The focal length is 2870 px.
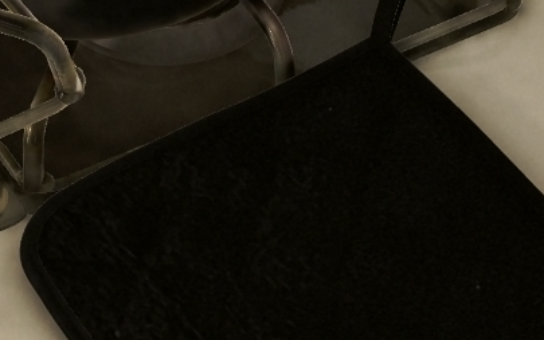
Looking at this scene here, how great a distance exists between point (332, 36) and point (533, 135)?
0.343 feet

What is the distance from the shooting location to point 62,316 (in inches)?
38.77

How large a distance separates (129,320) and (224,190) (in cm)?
6.8

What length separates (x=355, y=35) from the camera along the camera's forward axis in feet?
3.685

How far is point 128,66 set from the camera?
110.8cm

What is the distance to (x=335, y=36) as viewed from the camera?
112.2 cm

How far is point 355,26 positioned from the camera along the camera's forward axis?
1127 millimetres

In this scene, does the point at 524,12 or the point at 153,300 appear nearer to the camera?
the point at 153,300

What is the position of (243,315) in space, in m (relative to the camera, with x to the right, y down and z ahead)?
(-0.010, 0.050, 0.989)

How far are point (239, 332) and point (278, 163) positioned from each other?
80 mm

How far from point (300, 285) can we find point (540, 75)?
0.142 metres

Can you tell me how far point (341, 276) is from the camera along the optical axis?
100.2 cm

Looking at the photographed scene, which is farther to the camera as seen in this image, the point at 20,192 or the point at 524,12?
the point at 524,12

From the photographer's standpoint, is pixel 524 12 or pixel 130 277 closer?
pixel 130 277

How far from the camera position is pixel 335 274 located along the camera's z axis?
3.288 ft

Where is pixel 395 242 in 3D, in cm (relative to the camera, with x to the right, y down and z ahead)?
(4.4, 2.6, 101.1)

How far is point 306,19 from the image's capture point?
3.701 feet
